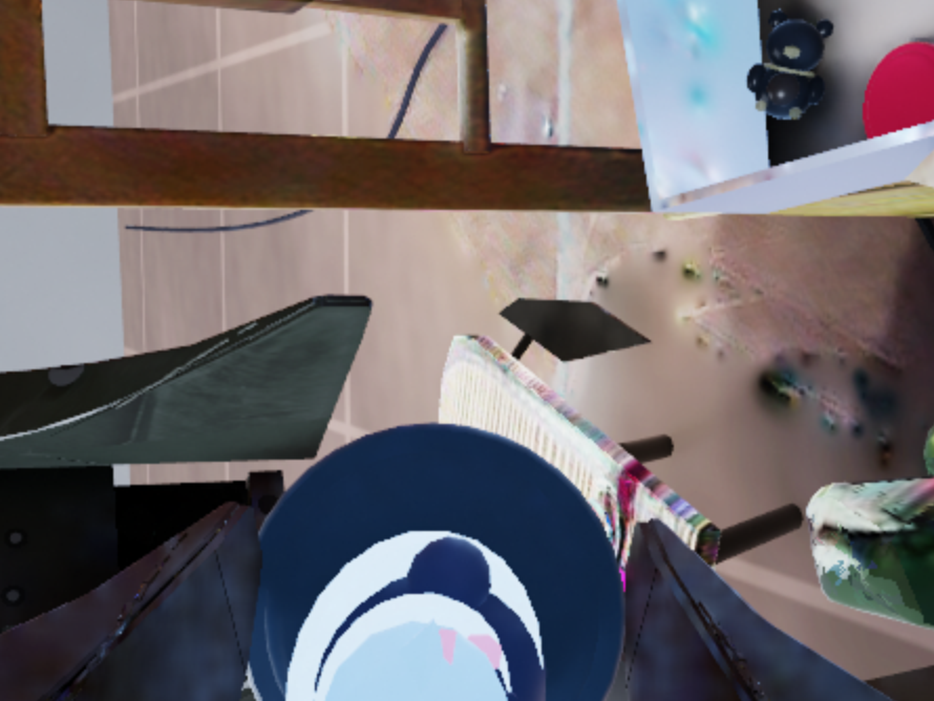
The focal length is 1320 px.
What is the distance that the fingertips are from the bear at pixel (773, 85) in cm? Round it. Reply in plain English. -> Distance is 42 cm.
